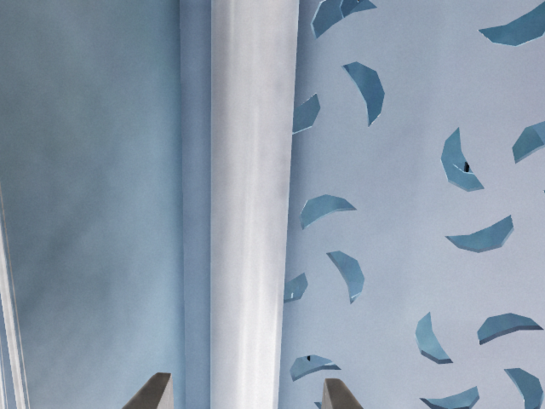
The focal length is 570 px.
Can you estimate how far the leg seen at column 241, row 376 is from point column 451, row 31? Tell me briefly.
Answer:
8.1 cm or so.
Guess how far the leg seen at column 241, row 376 is from the lens. Tell me briefly.
Answer:
The camera is 12.4 cm from the leg seen at column 241, row 376.
What distance is point column 179, row 274 from the camera at? Tell me briefly.
Answer:
Close to 13.6 cm.
What distance is point column 451, row 31 from the camera at? Tell me briefly.
Answer:
Depth: 10.4 cm.
At what distance from the camera does point column 174, row 54 appear? Tell me briefly.
Answer:
Around 11.8 cm.
what is distance of point column 191, row 301 to the camera
Tell me briefly.
Answer:
Close to 14.0 cm.
What's the distance to point column 145, row 404 from the camera position? Tell me briefly.
Answer:
9.0 cm.
